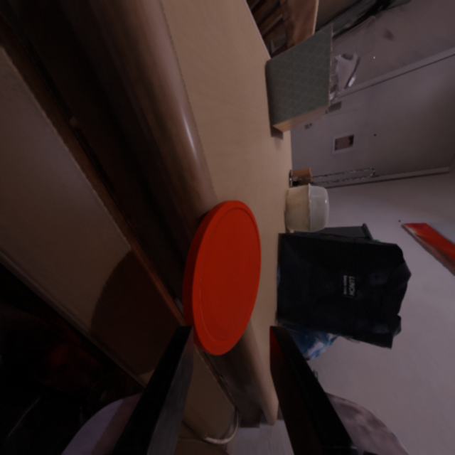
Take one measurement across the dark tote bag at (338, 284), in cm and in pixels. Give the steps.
True span ≈ 24.7 cm
Edges: (330, 333), (347, 236)
Span in pixels = √((347 - 330)² + (333 - 236)²) = 98 px
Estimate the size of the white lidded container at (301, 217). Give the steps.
True span ≈ 17.9 cm
Edges: (297, 187), (297, 231)
Span in pixels = 231 - 187 = 44 px
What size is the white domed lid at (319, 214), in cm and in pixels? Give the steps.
True span ≈ 16.5 cm
Edges: (319, 187), (319, 230)
Span in pixels = 230 - 187 = 43 px
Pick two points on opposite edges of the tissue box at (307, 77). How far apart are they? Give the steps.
True span ≈ 12.8 cm
Edges: (267, 77), (330, 77)
Span in pixels = 330 - 267 = 63 px
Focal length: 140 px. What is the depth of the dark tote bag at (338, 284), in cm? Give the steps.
Distance = focal length · true span / span in pixels = 140 · 24.7 / 98 = 35.3 cm
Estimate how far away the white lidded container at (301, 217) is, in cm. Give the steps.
Distance = focal length · true span / span in pixels = 140 · 17.9 / 44 = 57.0 cm
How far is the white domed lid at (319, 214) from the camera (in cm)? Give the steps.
Distance = focal length · true span / span in pixels = 140 · 16.5 / 43 = 53.7 cm
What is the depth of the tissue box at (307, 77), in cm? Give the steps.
Distance = focal length · true span / span in pixels = 140 · 12.8 / 63 = 28.4 cm
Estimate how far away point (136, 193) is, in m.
0.169
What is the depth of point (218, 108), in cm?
13.9
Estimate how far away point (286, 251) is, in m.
0.396
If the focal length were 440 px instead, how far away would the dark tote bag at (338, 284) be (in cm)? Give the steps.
Distance = focal length · true span / span in pixels = 440 · 24.7 / 98 = 110.9 cm
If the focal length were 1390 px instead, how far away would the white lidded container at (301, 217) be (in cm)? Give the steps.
Distance = focal length · true span / span in pixels = 1390 · 17.9 / 44 = 565.5 cm
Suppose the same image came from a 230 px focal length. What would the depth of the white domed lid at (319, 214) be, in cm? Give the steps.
Distance = focal length · true span / span in pixels = 230 · 16.5 / 43 = 88.3 cm
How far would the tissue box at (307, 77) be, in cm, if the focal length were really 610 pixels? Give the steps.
Distance = focal length · true span / span in pixels = 610 · 12.8 / 63 = 123.9 cm
